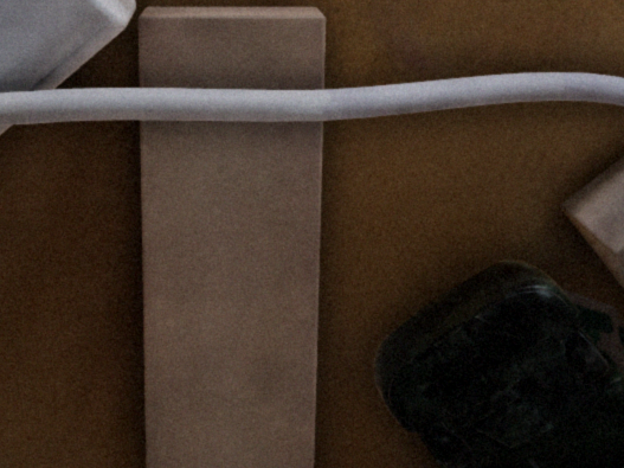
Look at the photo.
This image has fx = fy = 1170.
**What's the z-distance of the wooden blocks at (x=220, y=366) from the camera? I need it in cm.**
The range from the camera to the wooden blocks at (x=220, y=366) is 16.3 cm.

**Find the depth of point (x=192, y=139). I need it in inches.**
In camera coordinates, point (x=192, y=139) has a depth of 6.1 in.

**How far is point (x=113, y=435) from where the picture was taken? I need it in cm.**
The range from the camera to point (x=113, y=435) is 18.1 cm.

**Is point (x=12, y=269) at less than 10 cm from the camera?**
no

